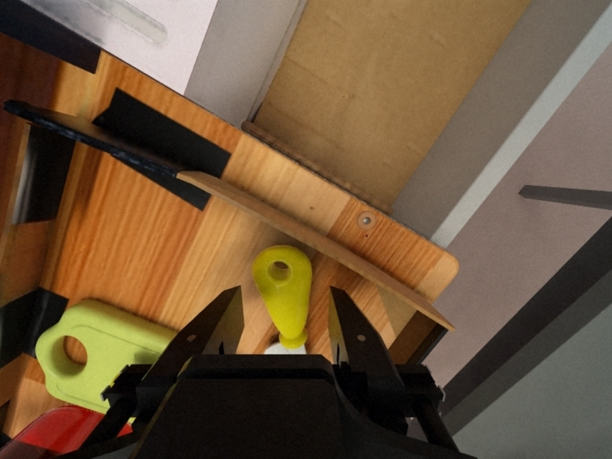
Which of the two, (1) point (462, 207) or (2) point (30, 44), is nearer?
(2) point (30, 44)

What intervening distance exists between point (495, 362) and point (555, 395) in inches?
2.03

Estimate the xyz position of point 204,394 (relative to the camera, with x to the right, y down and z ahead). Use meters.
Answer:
(-0.016, 0.026, 0.034)

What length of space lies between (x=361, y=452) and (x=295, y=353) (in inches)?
3.59

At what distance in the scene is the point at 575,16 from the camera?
128 millimetres

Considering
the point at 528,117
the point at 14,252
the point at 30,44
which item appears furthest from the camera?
the point at 528,117

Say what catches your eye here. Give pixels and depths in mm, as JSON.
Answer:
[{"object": "knife", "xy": [290, 281], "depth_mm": 110}]

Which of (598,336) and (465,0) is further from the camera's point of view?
(465,0)

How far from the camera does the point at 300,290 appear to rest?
0.112m

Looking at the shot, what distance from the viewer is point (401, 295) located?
102 millimetres

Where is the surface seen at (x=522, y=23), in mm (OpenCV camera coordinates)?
(169, -162, 172)

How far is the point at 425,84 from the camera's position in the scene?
0.191 metres

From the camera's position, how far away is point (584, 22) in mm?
121

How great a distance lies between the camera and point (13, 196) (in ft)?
0.302

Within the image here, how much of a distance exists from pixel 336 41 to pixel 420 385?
23.4 cm

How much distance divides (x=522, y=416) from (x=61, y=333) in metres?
0.293

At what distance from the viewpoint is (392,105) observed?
19.4cm

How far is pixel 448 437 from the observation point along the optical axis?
56 mm
